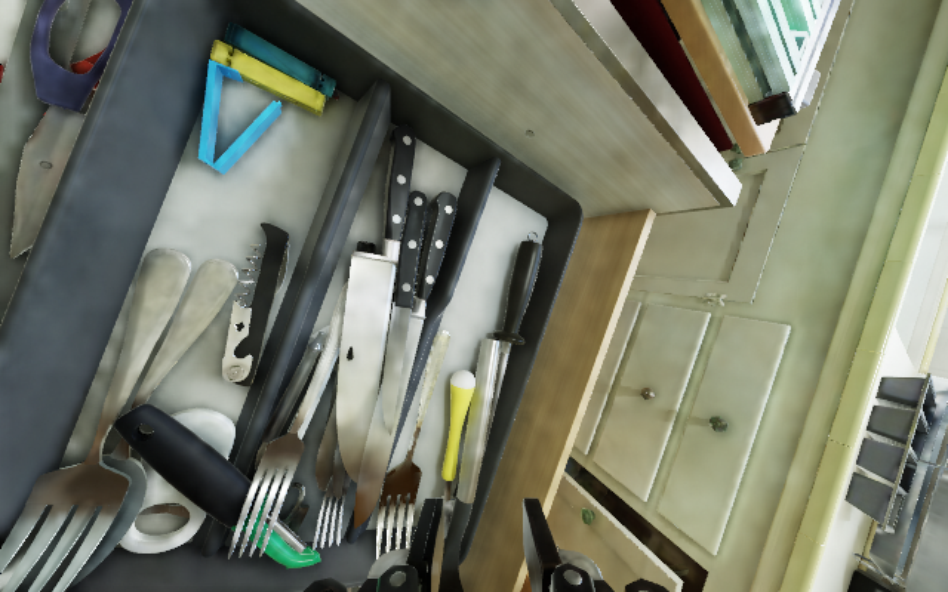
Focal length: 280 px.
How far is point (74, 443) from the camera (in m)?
0.18
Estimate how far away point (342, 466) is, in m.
0.25
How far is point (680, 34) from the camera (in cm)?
32.4
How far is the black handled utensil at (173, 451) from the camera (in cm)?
18.8
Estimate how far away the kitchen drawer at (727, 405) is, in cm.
57.0
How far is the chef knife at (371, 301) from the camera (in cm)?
22.9
